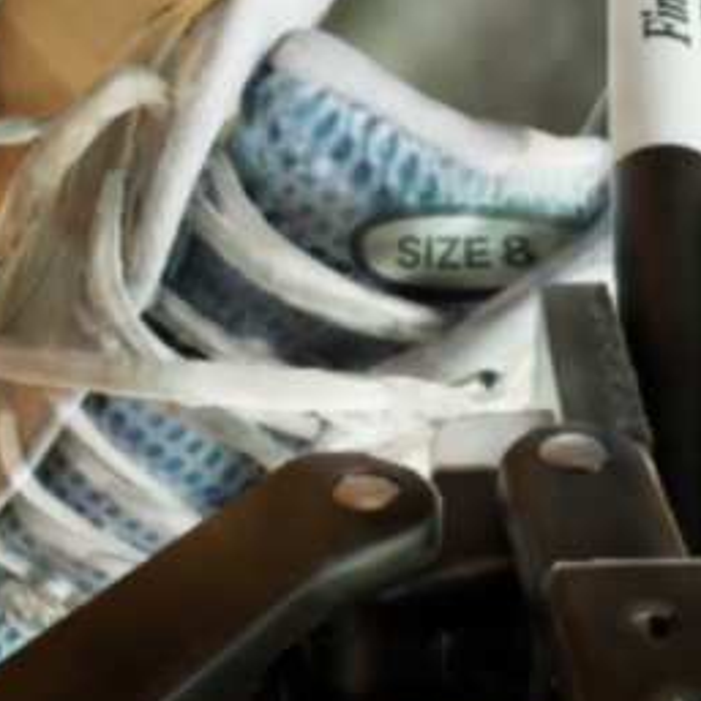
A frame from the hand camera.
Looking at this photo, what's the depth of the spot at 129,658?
0.100 m
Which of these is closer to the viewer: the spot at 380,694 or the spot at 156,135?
the spot at 380,694
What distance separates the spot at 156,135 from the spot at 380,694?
0.098 m
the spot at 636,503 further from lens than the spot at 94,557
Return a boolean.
false
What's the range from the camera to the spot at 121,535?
0.245 m
